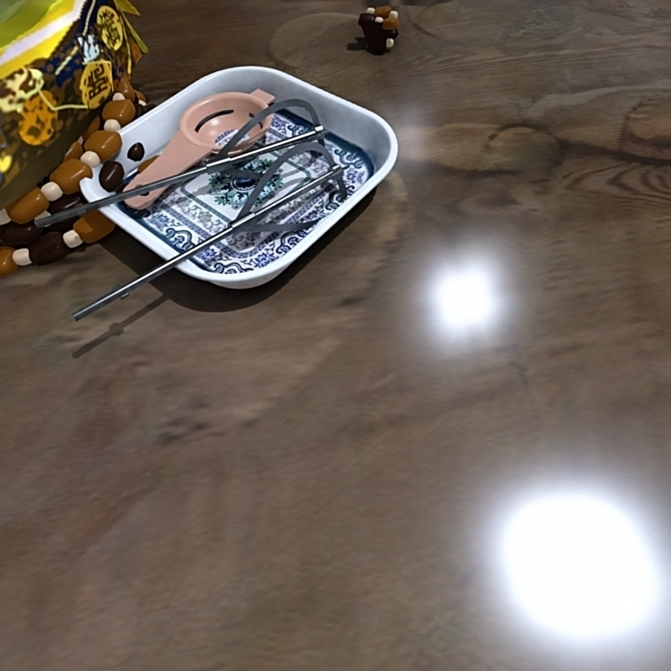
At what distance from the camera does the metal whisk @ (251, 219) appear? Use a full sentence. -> The metal whisk @ (251, 219) lies at roughly 0.231 m from the camera.
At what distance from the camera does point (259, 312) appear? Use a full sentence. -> Point (259, 312) lies at roughly 0.234 m from the camera.
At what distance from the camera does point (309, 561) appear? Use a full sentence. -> Point (309, 561) lies at roughly 0.175 m from the camera.
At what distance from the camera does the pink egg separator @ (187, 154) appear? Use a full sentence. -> The pink egg separator @ (187, 154) lies at roughly 0.270 m from the camera.
